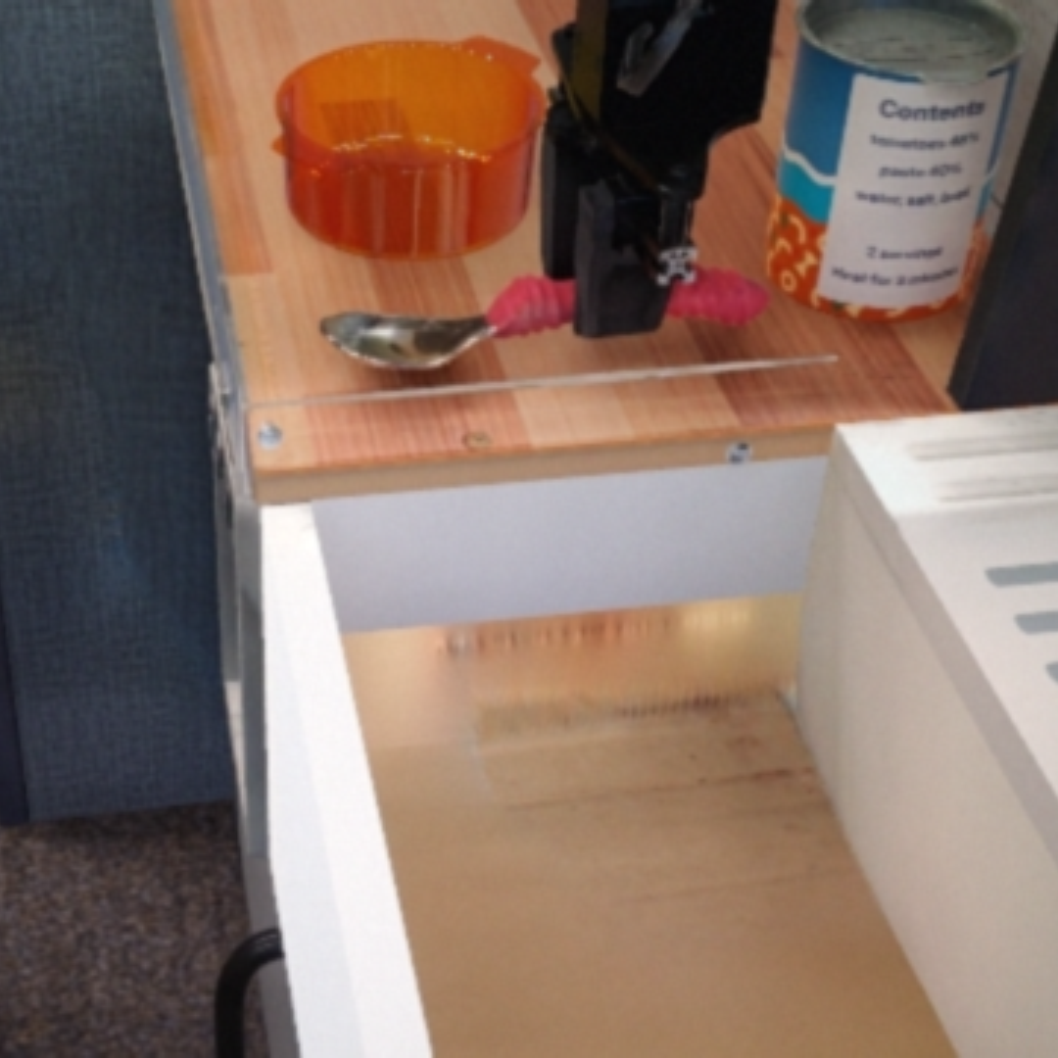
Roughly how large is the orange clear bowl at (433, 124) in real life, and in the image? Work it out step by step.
Physical span ≈ 8.1 cm
Edges: (282, 158), (537, 143)
Span in the image = √((537 − 282)² + (158 − 143)²) = 255 px
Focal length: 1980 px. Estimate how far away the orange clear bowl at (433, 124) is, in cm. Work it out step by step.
Depth = focal length × physical span / span in the image = 1980 × 8.1 / 255 = 62.9 cm
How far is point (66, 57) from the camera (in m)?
0.903
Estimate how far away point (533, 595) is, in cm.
57.9
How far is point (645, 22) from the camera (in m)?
0.494
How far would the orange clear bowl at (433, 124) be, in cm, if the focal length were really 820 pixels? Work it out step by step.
Depth = focal length × physical span / span in the image = 820 × 8.1 / 255 = 26.0 cm
